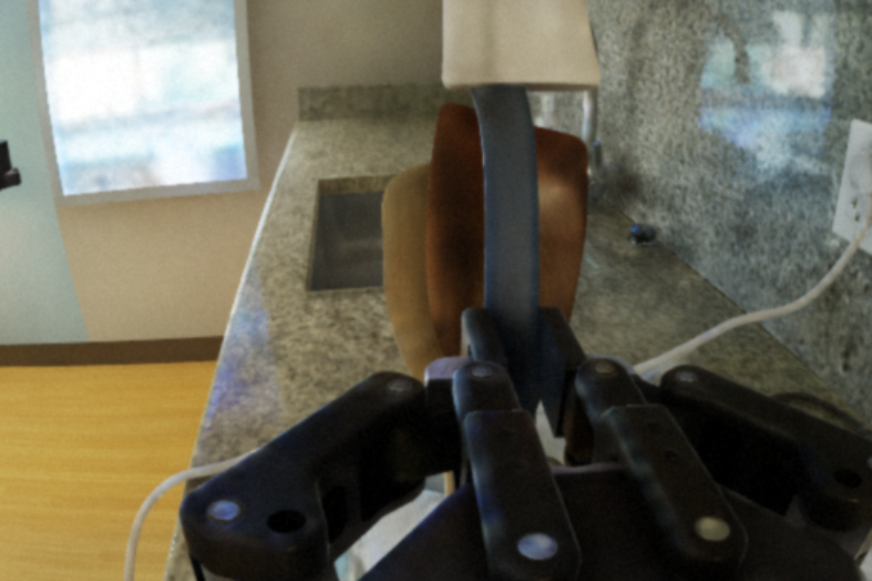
Looking at the image, how far left or right of the fingertips is the white power cord at (863, 178), in millimeters? -> Right 354 mm
In the wrist-mounted camera's picture, how far above or below the tool's aim does the white power cord at (863, 178) appear, in millimeters? -> Up 5 mm
How far ahead of the fingertips is the white power cord at (863, 178), measured along the gripper's pointing direction, in millimeters? -> Approx. 243 mm
